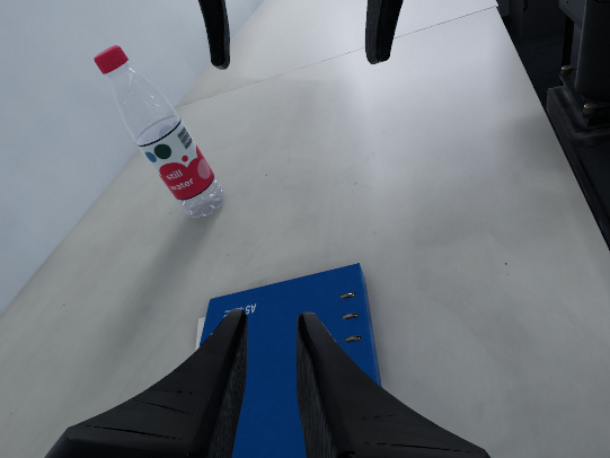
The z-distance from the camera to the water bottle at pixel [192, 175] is 44.5 centimeters.
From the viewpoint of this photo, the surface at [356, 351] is 27.1 centimeters away.
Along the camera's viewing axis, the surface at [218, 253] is 42.9 centimeters out.
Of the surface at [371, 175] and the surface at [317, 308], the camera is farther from the surface at [371, 175].
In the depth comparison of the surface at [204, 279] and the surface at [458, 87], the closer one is the surface at [204, 279].
